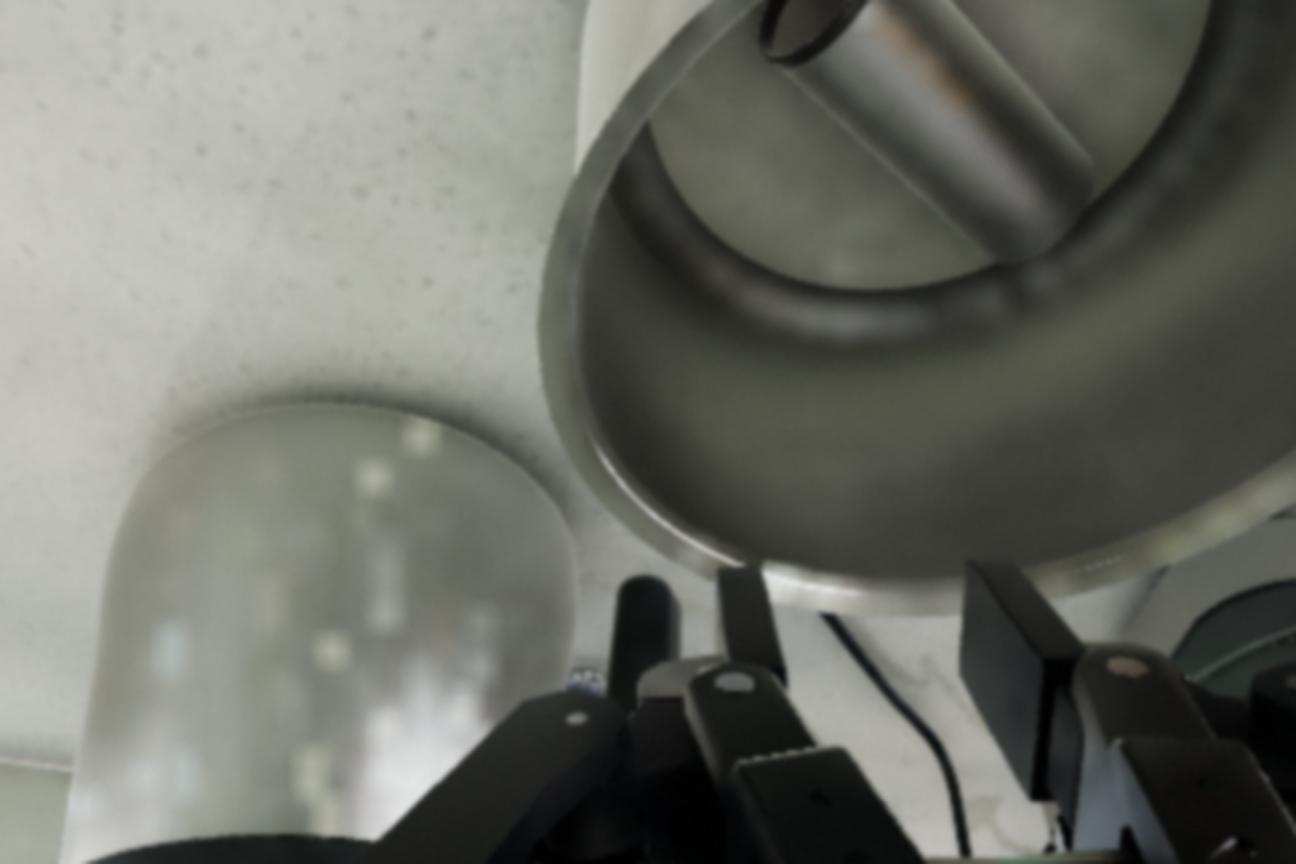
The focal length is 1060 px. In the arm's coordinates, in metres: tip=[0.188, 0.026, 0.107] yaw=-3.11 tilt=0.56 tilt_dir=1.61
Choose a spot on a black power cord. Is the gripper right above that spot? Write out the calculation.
Black power cord: at (850, 642)
Going straight down, the gripper lands at: (770, 118)
Offset right in the image ≈ 0.048 m
Offset up in the image ≈ -0.245 m
Image right, in the arm's axes = (cos(yaw), sin(yaw)) = (cos(-3.11), sin(-3.11)) = (-1.000, -0.032)
Image up, in the arm's axes = (-sin(yaw), cos(yaw)) = (0.032, -1.000)
Move = offset right · image right + offset up · image up = 0.048 · (-1.000, -0.032) + (-0.245) · (0.032, -1.000) = (-0.056, 0.243) m
Target = tip + move = (0.188, 0.026) + (-0.056, 0.243) = (0.132, 0.269) m
Distance to move = √((-0.056)² + 0.243²) = 0.249 m
Lined up (within 0.02 m)? 0.249 ≥ 0.02, so no
